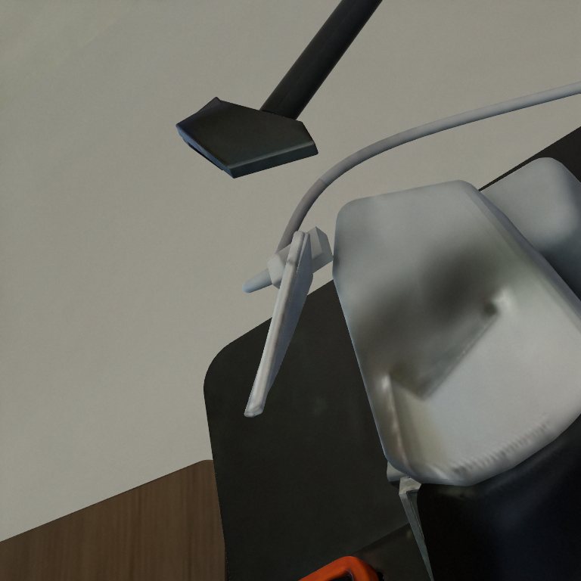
Q1. In three-dimensional space, how far apart are the white cable at pixel 502,106 and the spot at 99,41?
A1. 1840 millimetres

Q2. Tell me the distance between the spot at 324,396 and the spot at 373,436.
A2. 36 millimetres

Q3. The white cable at pixel 502,106 further away than the spot at 30,257?
A3. no

